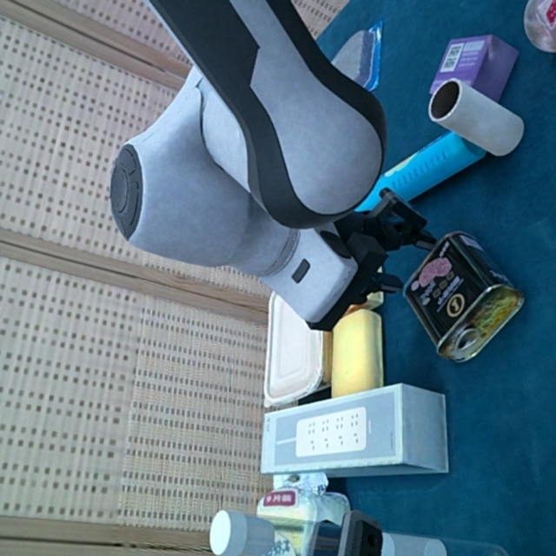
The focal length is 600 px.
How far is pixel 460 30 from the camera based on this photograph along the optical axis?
773mm

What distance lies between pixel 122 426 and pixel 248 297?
0.39m

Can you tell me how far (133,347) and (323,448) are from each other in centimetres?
59.6

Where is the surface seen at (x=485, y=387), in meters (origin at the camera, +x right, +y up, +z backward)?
(0.204, -0.107, -0.589)

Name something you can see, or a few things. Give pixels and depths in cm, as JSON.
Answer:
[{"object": "white cardboard tube", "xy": [484, 115], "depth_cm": 60.8}, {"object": "white power strip box", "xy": [371, 431], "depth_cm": 61.3}, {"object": "black tin can", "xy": [464, 279], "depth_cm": 58.4}]

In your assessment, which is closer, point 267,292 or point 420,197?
point 420,197

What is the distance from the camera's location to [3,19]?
1199 mm

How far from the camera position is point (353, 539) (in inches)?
12.24

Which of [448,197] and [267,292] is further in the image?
[267,292]

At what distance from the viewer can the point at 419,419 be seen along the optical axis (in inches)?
23.42

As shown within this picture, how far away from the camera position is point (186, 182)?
428mm

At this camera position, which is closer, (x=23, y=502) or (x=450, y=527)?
(x=450, y=527)

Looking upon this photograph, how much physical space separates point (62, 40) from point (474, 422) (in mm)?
1141

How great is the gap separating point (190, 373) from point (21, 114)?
1.990 ft

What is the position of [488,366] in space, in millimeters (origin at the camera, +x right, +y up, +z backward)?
(209, -87, -593)

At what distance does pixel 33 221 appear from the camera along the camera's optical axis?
1.12m

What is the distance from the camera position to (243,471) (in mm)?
1193

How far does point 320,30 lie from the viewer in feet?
4.48
